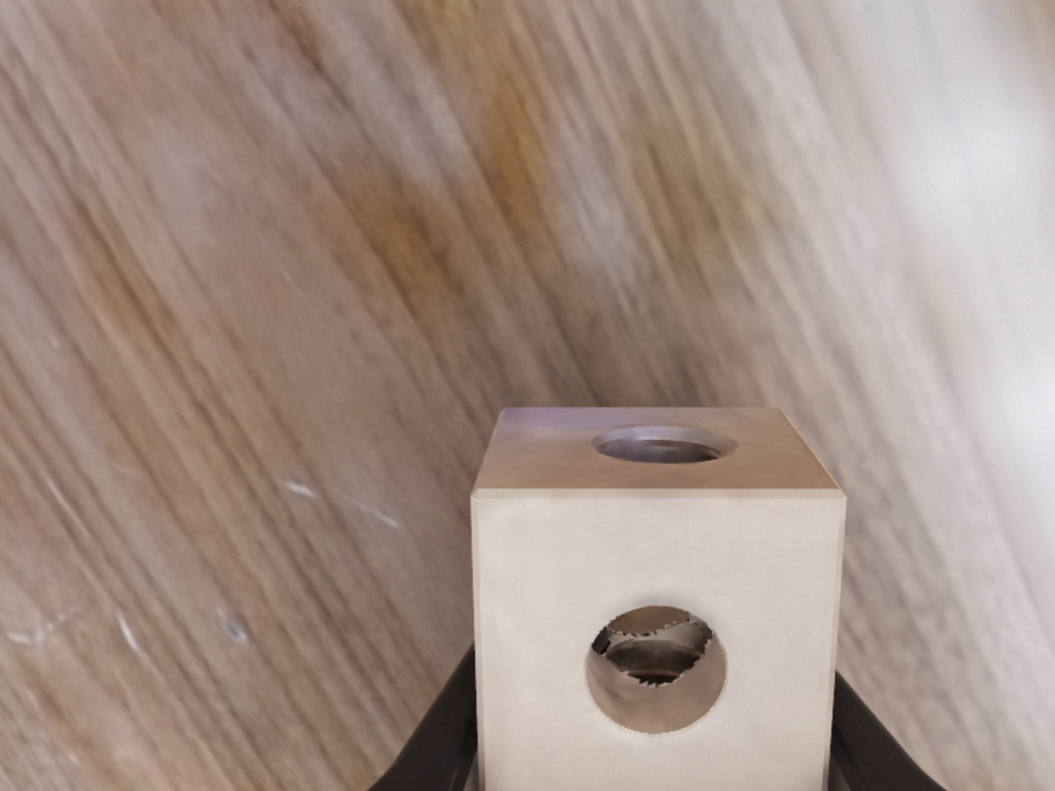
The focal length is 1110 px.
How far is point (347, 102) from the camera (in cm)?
19.4
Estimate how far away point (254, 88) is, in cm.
19.6
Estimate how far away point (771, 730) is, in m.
0.092
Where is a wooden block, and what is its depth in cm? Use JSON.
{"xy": [633, 647], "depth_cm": 11.2}
